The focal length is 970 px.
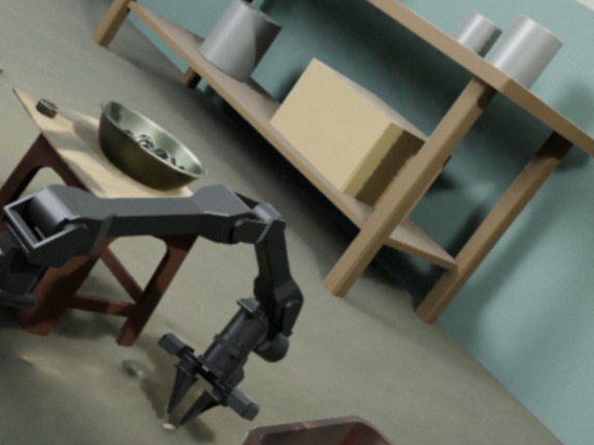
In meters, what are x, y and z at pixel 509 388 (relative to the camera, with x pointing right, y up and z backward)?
(0.656, -0.515, -3.035)

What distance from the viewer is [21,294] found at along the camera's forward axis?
1.135 meters

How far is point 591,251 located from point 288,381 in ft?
4.455

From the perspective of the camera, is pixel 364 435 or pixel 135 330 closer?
pixel 364 435

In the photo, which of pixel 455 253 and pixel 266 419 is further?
pixel 455 253

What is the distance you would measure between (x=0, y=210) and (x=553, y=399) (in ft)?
6.321

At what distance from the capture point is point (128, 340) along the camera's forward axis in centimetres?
166.8

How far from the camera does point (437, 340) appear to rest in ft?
9.907

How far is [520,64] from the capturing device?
290.6 centimetres

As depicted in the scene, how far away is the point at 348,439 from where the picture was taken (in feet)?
3.863

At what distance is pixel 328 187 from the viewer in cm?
287.4

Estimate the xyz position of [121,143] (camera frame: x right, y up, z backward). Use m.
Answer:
(-0.276, 0.123, -1.504)

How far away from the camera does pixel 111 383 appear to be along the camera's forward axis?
5.021 feet

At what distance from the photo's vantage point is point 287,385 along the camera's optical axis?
6.468ft

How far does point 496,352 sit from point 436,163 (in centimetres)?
76.2

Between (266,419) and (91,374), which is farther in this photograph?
(266,419)

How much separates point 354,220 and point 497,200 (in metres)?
0.655
